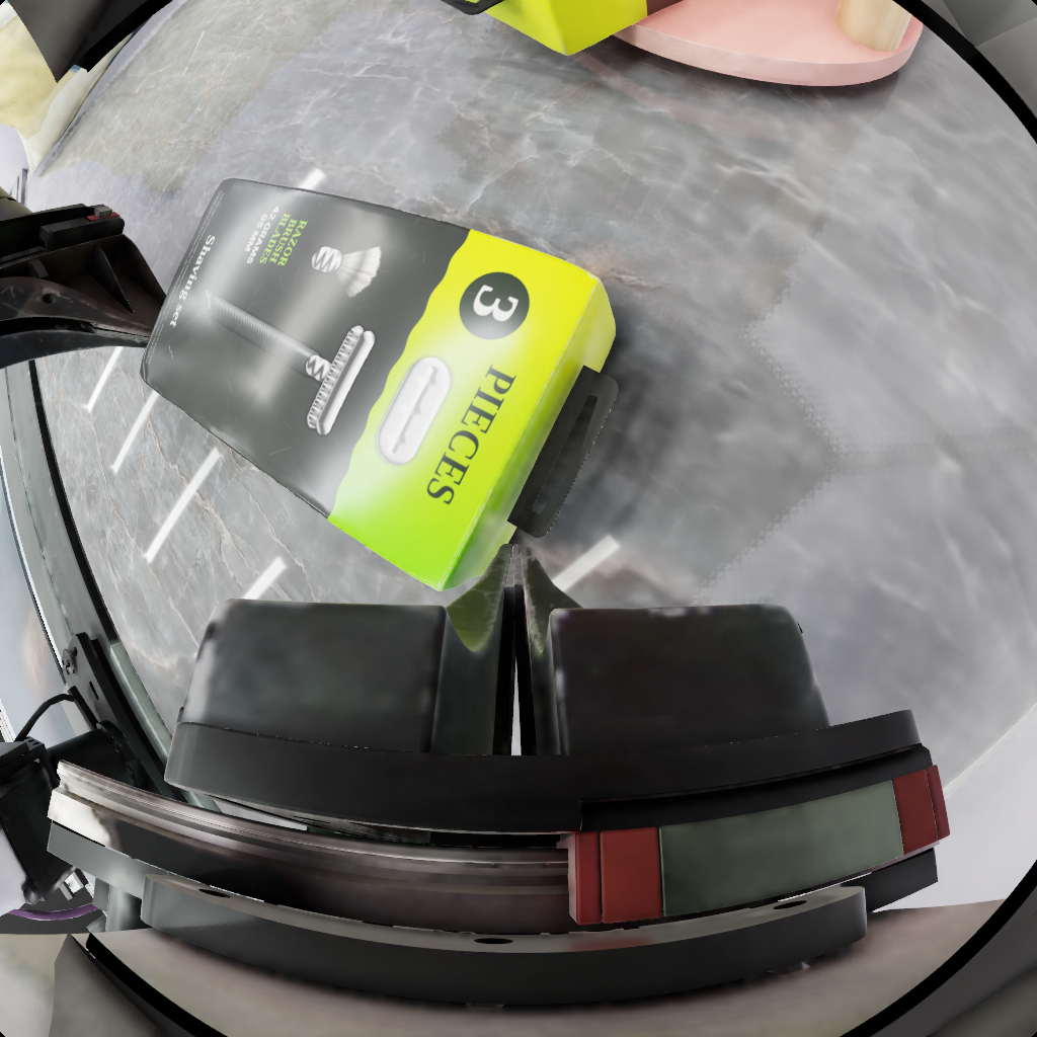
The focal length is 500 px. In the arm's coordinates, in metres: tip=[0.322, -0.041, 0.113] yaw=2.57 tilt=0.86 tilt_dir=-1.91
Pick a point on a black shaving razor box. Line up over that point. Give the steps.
Black shaving razor box: pixel (425, 431)
Spot straight below the gripper: (547, 530)
Gap right in the picture ≈ -0.024 m
Gap up in the picture ≈ 0.031 m
Picture right, in the arm's axes = (cos(yaw), sin(yaw)) = (cos(2.57), sin(2.57)) = (-0.841, 0.541)
Picture up, in the arm's axes = (-sin(yaw), cos(yaw)) = (-0.541, -0.841)
Move = gap right · picture right + gap up · picture up = -0.024 · (-0.841, 0.541) + 0.031 · (-0.541, -0.841) = (0.003, -0.039) m
Target = tip + move = (0.322, -0.041) + (0.003, -0.039) = (0.325, -0.080) m
Distance to move = √(0.003² + (-0.039)²) = 0.039 m
Lined up to begin with (within 0.02 m)? 0.039 ≥ 0.02, so no
